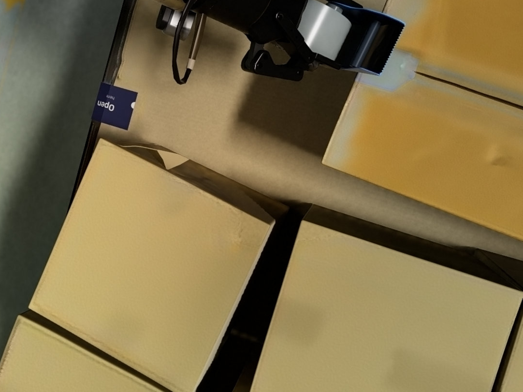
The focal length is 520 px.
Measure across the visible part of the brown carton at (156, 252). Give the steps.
True span ~ 31.1 cm
Edge pixels: (108, 354), (199, 163)
Span in pixels = sqrt((199 - 108)**2 + (354 - 163)**2) = 212 px
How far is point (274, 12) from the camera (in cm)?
49.4
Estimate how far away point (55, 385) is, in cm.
71.1
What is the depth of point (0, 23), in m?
2.08
